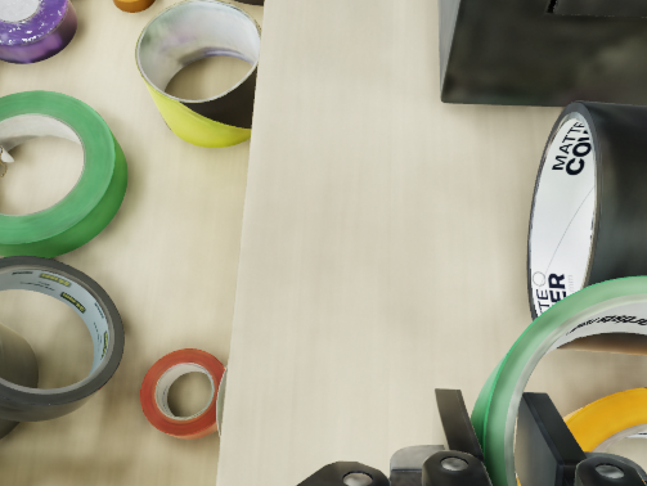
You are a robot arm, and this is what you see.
the purple tape near column 26, row 8 depth value: 20.5 inches
sensor-to-green tape near column 18, row 121 distance: 18.8 inches
depth at the spot at column 473, row 439: 5.2 inches
